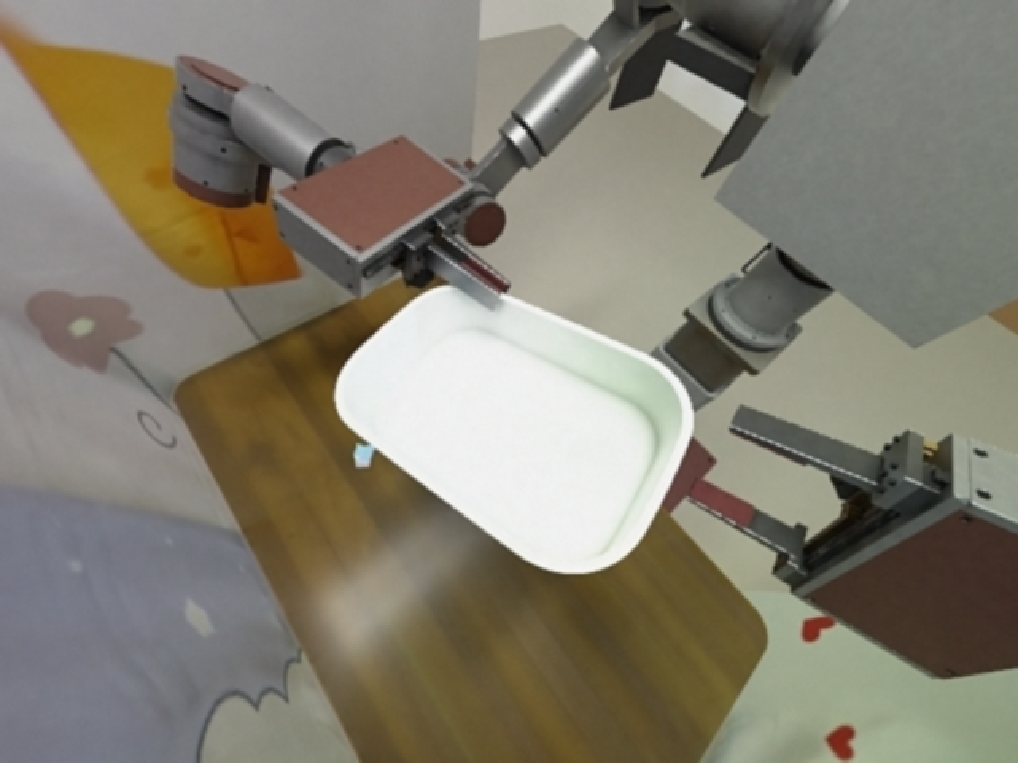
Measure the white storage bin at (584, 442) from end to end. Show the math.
True span ≈ 25.3 cm
Edges: (362, 345), (664, 496)
Span in pixels = √((664 − 362)² + (496 − 345)²) = 338 px
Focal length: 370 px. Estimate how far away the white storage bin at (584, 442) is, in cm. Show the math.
Distance from the camera = focal length × true span ÷ span in pixels = 370 × 25.3 ÷ 338 = 27.7 cm
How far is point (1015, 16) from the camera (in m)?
0.268
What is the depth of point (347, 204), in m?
0.291
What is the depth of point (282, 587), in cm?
57.4
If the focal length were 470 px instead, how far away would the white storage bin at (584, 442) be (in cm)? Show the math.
Distance from the camera = focal length × true span ÷ span in pixels = 470 × 25.3 ÷ 338 = 35.2 cm
